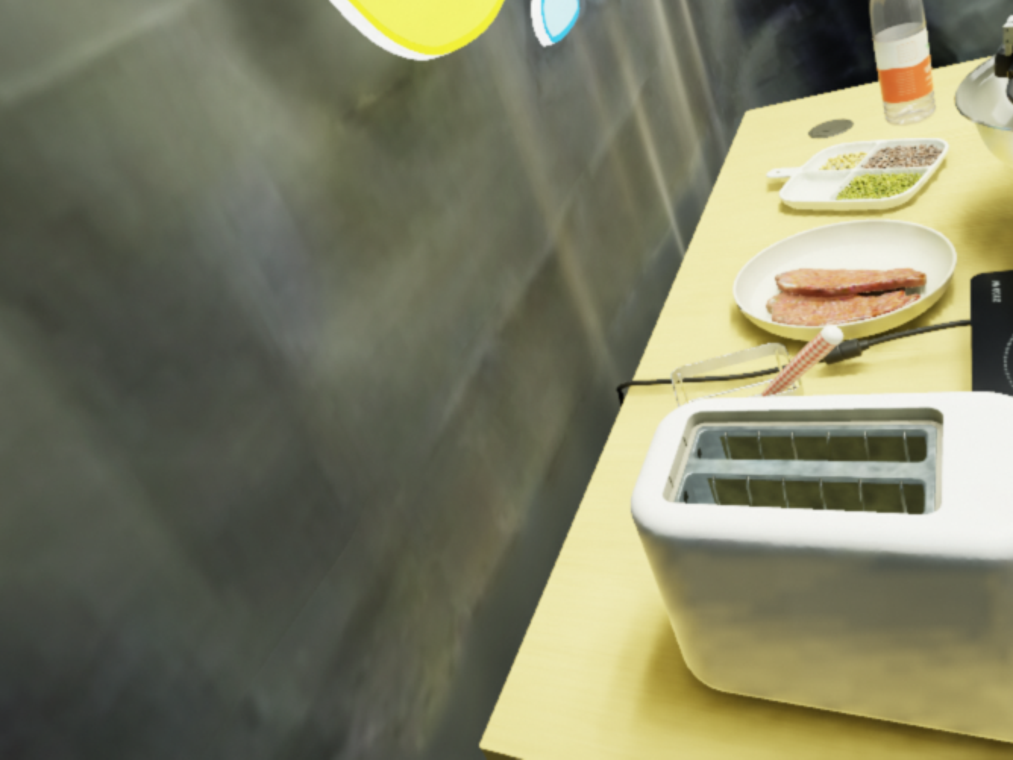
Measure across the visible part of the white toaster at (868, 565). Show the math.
Physical size ≈ 20.2 cm
Edge pixels: (843, 712), (899, 393)
Size in the image = √((899 − 843)² + (712 − 393)²) = 324 px
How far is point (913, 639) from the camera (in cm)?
46.9
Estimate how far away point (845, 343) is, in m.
0.796
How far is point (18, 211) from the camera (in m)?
0.443
